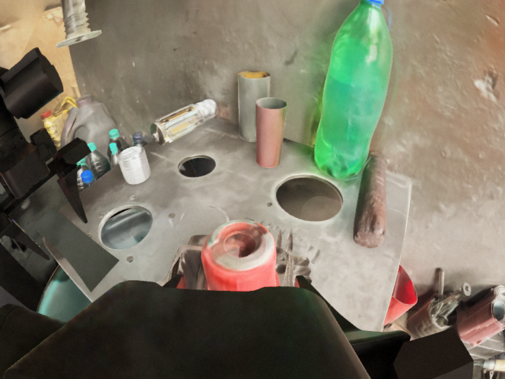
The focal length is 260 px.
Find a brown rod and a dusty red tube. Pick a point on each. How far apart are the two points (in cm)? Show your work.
Brown rod: at (372, 178), depth: about 32.8 cm
Dusty red tube: at (271, 113), depth: about 33.1 cm
Difference in the image plane: about 16.4 cm
Depth difference = 33.1 - 32.8 = 0.3 cm
Total distance = sqrt(difference in the image plane^2 + depth difference^2) = sqrt(16.4^2 + 0.3^2) = 16.4 cm
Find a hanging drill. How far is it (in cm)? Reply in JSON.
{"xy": [76, 14], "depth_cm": 9.6}
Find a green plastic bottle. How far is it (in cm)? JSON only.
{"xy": [359, 45], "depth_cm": 24.5}
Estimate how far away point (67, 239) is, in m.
0.28
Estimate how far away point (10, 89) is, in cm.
17.3
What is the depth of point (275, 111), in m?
0.33
